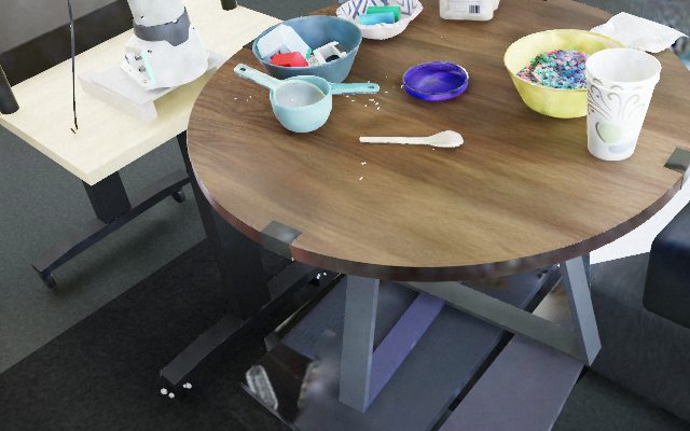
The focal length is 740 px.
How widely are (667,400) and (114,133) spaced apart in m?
1.444

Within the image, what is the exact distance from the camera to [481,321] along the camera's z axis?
1362 mm

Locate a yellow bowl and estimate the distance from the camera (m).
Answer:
(566, 108), 1.033 m

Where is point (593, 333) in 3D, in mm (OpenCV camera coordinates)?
(421, 200, 1259)

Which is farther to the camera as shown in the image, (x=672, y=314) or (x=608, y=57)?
(x=672, y=314)

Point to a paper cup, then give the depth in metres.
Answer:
[622,67], 0.963 metres

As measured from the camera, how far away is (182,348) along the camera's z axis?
2237mm

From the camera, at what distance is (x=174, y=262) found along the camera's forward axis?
253.9 centimetres

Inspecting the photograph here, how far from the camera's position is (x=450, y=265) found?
0.863 metres

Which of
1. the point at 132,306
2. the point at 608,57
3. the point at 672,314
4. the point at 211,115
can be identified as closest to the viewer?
the point at 608,57

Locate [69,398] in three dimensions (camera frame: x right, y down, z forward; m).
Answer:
(-0.793, 0.526, 2.139)

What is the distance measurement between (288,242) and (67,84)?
3.799 feet

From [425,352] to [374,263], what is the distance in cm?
49.2

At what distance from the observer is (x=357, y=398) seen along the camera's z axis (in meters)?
1.233

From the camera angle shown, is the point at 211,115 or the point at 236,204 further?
the point at 211,115

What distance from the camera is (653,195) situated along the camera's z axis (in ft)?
3.015

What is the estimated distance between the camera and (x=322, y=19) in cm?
125.0

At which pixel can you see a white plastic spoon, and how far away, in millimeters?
(438, 139), 1055 millimeters

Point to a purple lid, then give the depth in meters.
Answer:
[422,84], 1.170 meters

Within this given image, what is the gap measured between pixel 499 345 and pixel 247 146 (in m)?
0.596

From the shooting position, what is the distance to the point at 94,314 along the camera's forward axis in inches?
94.08
